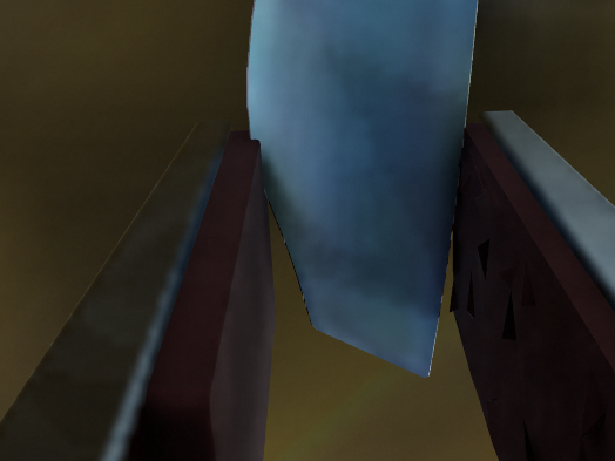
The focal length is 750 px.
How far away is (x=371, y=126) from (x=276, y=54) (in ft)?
0.036

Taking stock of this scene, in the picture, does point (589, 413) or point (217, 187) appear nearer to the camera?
point (589, 413)

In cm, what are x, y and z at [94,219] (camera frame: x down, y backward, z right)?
(-0.2, -15.7, -4.4)

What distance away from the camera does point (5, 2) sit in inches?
5.48

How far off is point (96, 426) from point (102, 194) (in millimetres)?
127

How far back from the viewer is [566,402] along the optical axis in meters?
0.042

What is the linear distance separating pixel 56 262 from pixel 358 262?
0.103 m

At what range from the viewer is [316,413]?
0.177 m

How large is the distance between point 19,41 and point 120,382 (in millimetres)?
123

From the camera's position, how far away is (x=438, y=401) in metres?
0.175

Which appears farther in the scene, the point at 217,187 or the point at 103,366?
the point at 217,187

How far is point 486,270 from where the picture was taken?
0.202ft

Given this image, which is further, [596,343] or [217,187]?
[217,187]

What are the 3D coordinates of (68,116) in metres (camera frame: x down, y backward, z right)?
(-0.022, -0.148, -0.046)

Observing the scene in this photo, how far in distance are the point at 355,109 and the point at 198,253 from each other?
26 mm

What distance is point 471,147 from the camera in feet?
0.221

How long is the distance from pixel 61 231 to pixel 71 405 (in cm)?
13.1

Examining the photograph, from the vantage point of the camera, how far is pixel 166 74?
0.473 ft

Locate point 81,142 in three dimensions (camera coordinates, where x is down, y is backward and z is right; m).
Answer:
(-0.017, -0.150, -0.044)

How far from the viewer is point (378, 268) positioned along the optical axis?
76 mm

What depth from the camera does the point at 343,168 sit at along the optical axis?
7.2 cm
